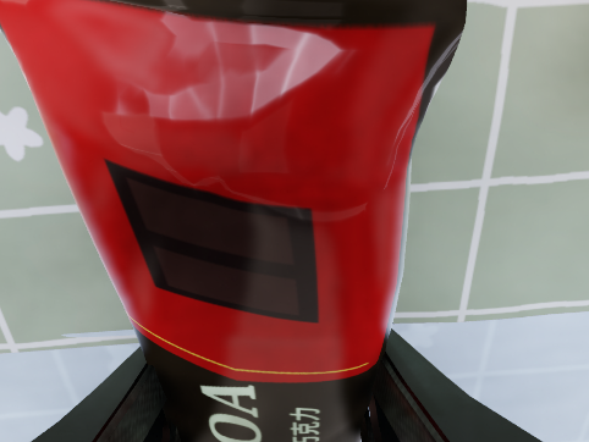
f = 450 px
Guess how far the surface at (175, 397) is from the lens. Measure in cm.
8.3 centimeters.

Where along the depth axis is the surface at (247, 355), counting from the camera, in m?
0.070 meters.

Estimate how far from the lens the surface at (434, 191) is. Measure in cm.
12.9 centimeters.

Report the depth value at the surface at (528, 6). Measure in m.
0.108 meters.

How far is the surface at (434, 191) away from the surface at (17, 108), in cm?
11.1 centimeters.

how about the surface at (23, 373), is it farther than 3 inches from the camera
Yep.

